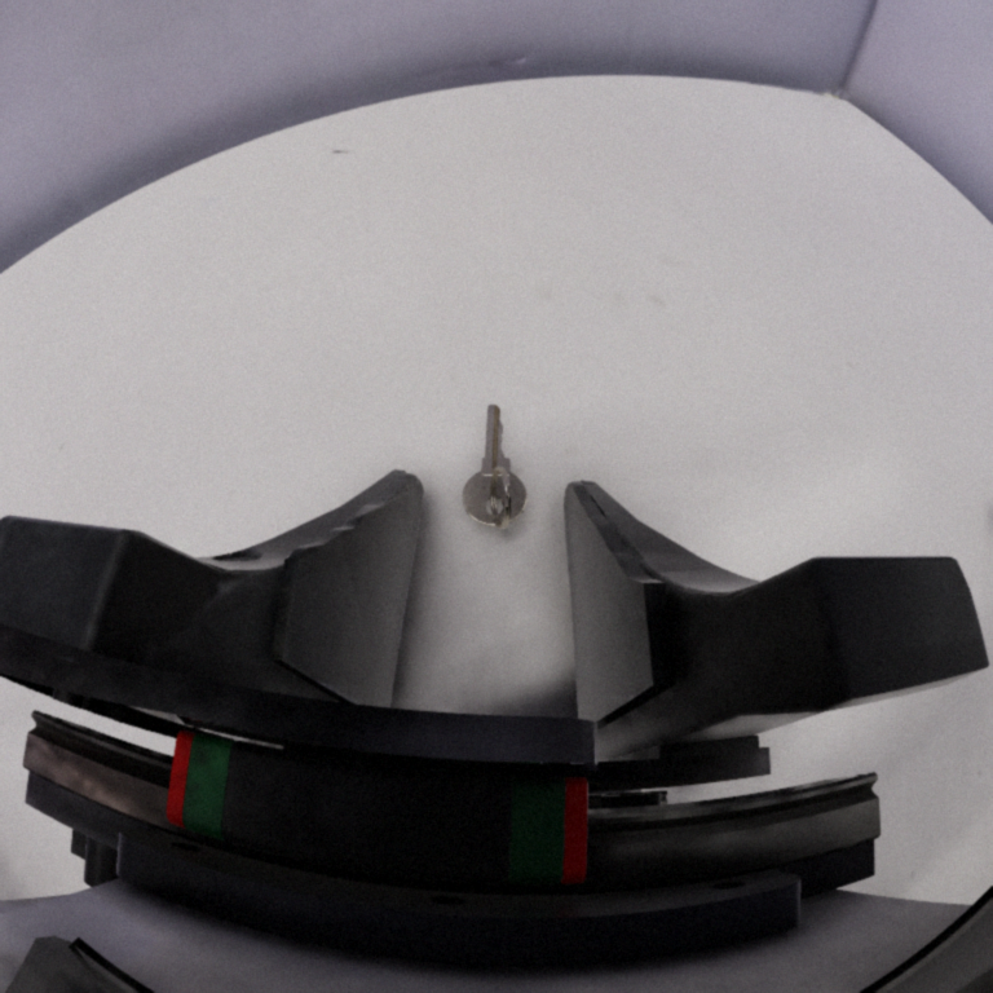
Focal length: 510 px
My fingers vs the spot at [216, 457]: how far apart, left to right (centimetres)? Probably 10.1 centimetres to the left.
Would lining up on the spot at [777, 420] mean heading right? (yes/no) yes
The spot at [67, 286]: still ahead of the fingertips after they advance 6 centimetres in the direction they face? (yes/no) yes
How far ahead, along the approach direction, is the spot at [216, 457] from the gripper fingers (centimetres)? 1.2 centimetres.
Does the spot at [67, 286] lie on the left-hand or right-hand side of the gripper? From what I can see, left.
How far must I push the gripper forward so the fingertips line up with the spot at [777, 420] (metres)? Approx. 0.036 metres.
